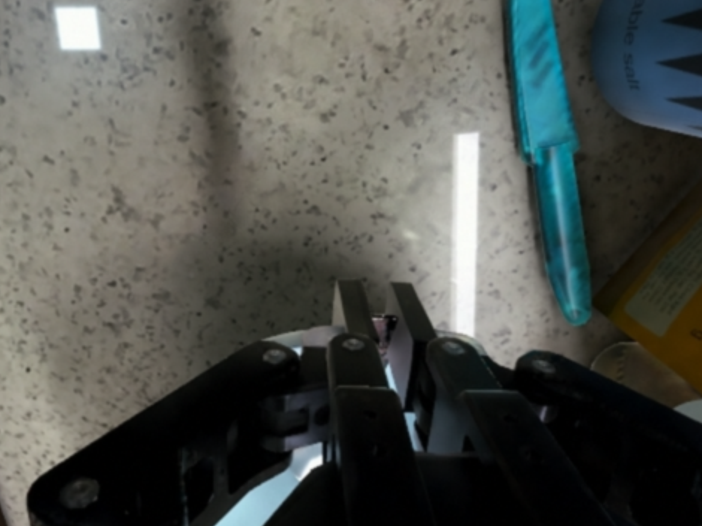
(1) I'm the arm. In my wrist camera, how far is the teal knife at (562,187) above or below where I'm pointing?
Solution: Up by 0.016m.
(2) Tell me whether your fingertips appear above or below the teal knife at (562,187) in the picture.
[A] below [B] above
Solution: [A] below
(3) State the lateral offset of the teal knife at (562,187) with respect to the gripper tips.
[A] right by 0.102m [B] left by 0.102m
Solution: [A] right by 0.102m
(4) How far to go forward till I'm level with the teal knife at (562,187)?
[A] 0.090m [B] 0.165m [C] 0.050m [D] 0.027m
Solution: [A] 0.090m
